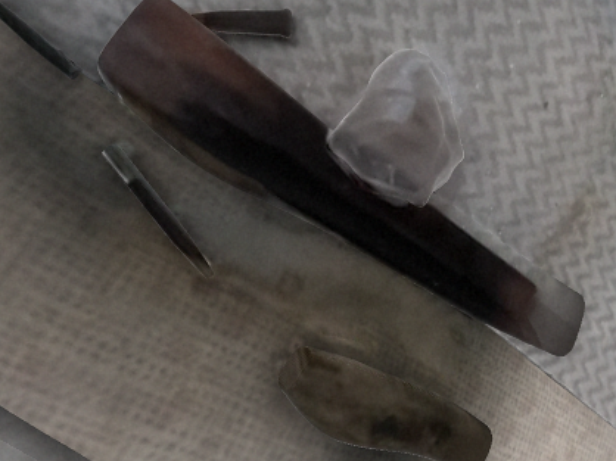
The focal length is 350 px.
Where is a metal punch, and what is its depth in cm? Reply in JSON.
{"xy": [177, 229], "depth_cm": 16.0}
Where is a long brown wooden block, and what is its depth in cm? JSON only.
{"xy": [270, 162], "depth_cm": 17.8}
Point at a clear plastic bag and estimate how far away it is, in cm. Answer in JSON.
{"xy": [375, 137], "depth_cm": 17.3}
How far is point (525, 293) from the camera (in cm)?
25.4
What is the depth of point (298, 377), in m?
0.159
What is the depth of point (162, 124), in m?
0.161
